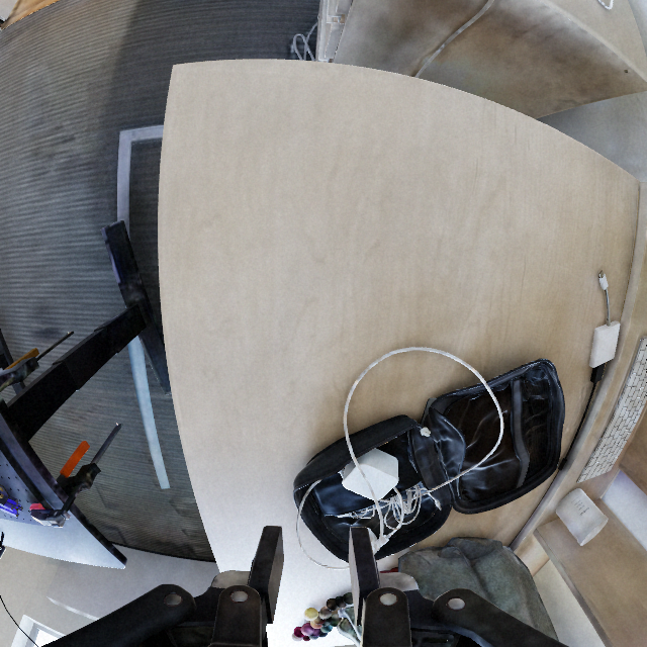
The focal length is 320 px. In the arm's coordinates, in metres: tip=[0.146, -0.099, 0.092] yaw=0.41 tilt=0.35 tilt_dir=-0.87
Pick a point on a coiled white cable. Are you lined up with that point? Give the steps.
Coiled white cable: at (408, 507)
Spot straight below the gripper: (299, 365)
Gap right in the image ≈ 0.115 m
Gap up in the image ≈ -0.173 m
Image right, in the arm's axes = (cos(yaw), sin(yaw)) = (cos(0.41), sin(0.41)) = (0.917, 0.399)
Image up, in the arm's axes = (-sin(yaw), cos(yaw)) = (-0.399, 0.917)
Move = gap right · image right + gap up · image up = 0.115 · (0.917, 0.399) + (-0.173) · (-0.399, 0.917) = (0.174, -0.113) m
Target = tip + move = (0.146, -0.099) + (0.174, -0.113) = (0.320, -0.212) m
Distance to move = √(0.174² + (-0.113)²) = 0.207 m
Lined up (within 0.02 m)? 0.207 ≥ 0.02, so no
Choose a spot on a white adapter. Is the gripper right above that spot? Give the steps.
White adapter: at (606, 346)
Spot straight below the gripper: (299, 365)
Gap right in the image ≈ 0.396 m
Gap up in the image ≈ -0.003 m
Image right, in the arm's axes = (cos(yaw), sin(yaw)) = (cos(0.41), sin(0.41)) = (0.917, 0.399)
Image up, in the arm's axes = (-sin(yaw), cos(yaw)) = (-0.399, 0.917)
Move = gap right · image right + gap up · image up = 0.396 · (0.917, 0.399) + (-0.003) · (-0.399, 0.917) = (0.364, 0.155) m
Target = tip + move = (0.146, -0.099) + (0.364, 0.155) = (0.510, 0.056) m
Distance to move = √(0.364² + 0.155²) = 0.396 m
Lined up (within 0.02 m)? 0.396 ≥ 0.02, so no
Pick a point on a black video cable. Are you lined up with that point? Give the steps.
Black video cable: at (597, 371)
Spot straight below the gripper: (299, 365)
Gap right in the image ≈ 0.395 m
Gap up in the image ≈ -0.041 m
Image right, in the arm's axes = (cos(yaw), sin(yaw)) = (cos(0.41), sin(0.41)) = (0.917, 0.399)
Image up, in the arm's axes = (-sin(yaw), cos(yaw)) = (-0.399, 0.917)
Move = gap right · image right + gap up · image up = 0.395 · (0.917, 0.399) + (-0.041) · (-0.399, 0.917) = (0.379, 0.120) m
Target = tip + move = (0.146, -0.099) + (0.379, 0.120) = (0.525, 0.021) m
Distance to move = √(0.379² + 0.120²) = 0.398 m
Lined up (within 0.02 m)? 0.398 ≥ 0.02, so no
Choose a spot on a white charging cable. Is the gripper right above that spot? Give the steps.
White charging cable: at (385, 538)
Spot straight below the gripper: (299, 365)
Gap right in the image ≈ 0.095 m
Gap up in the image ≈ -0.234 m
Image right, in the arm's axes = (cos(yaw), sin(yaw)) = (cos(0.41), sin(0.41)) = (0.917, 0.399)
Image up, in the arm's axes = (-sin(yaw), cos(yaw)) = (-0.399, 0.917)
Move = gap right · image right + gap up · image up = 0.095 · (0.917, 0.399) + (-0.234) · (-0.399, 0.917) = (0.180, -0.177) m
Target = tip + move = (0.146, -0.099) + (0.180, -0.177) = (0.326, -0.276) m
Distance to move = √(0.180² + (-0.177)²) = 0.252 m
Lined up (within 0.02 m)? 0.252 ≥ 0.02, so no
